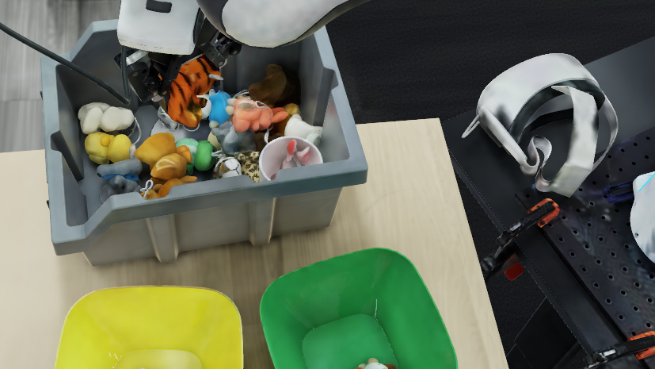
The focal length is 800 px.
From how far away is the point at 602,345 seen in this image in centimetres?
102.5

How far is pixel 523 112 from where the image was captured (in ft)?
3.648

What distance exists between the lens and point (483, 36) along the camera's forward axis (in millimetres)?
2454

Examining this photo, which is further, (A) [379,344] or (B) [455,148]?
(B) [455,148]

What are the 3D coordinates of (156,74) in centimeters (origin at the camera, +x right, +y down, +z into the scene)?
(-17.9, -11.4, 83.9)

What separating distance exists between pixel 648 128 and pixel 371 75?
3.921 ft

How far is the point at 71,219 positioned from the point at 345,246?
1.120 ft

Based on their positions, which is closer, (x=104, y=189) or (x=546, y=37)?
(x=104, y=189)

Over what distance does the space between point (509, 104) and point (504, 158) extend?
9.1 cm

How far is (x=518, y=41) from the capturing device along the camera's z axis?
2.455 metres

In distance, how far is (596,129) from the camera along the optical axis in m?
1.020

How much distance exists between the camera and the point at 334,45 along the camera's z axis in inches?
93.83

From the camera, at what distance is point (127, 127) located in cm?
108.1

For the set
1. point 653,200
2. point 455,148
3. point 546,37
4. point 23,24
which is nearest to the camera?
point 653,200

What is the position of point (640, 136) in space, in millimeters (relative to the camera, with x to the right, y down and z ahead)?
(469, -71, 1196)

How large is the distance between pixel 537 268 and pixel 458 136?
0.229m

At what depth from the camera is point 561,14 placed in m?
2.531
